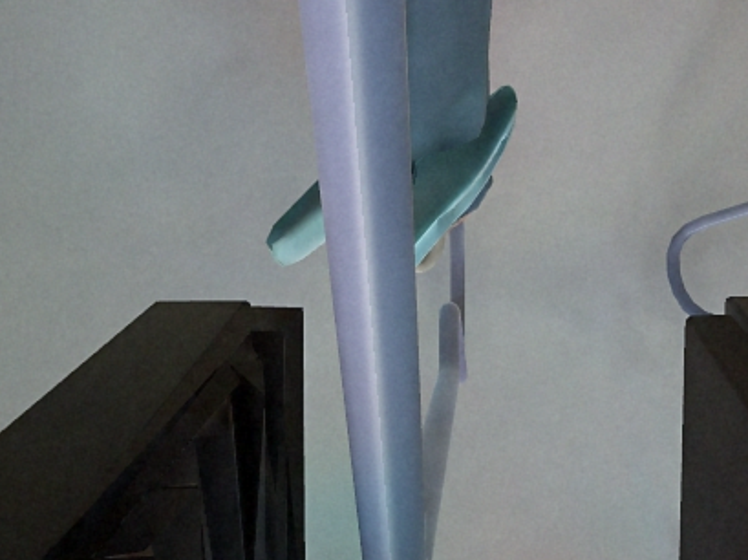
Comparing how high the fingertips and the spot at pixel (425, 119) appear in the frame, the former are lower.
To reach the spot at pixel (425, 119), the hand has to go left.
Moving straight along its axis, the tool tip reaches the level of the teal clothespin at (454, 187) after 145mm.
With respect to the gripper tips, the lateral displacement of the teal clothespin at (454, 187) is 5mm left.
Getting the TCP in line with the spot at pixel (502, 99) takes 4mm right and 15mm up.
